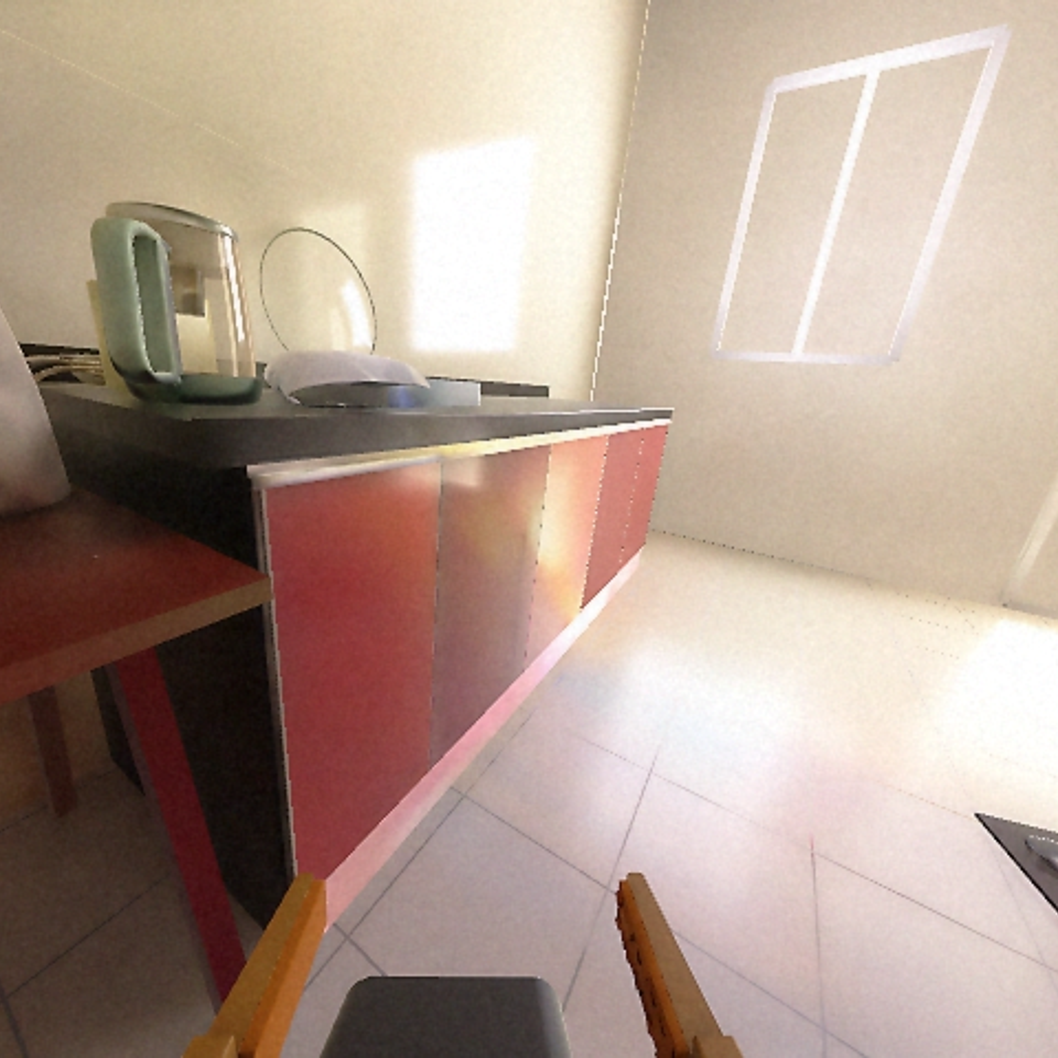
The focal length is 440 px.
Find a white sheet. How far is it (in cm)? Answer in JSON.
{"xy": [353, 364], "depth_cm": 60.1}
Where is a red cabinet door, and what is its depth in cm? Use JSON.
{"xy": [353, 554], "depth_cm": 53.1}
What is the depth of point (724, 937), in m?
0.70
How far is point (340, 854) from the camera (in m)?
0.65
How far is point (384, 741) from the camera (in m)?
0.68
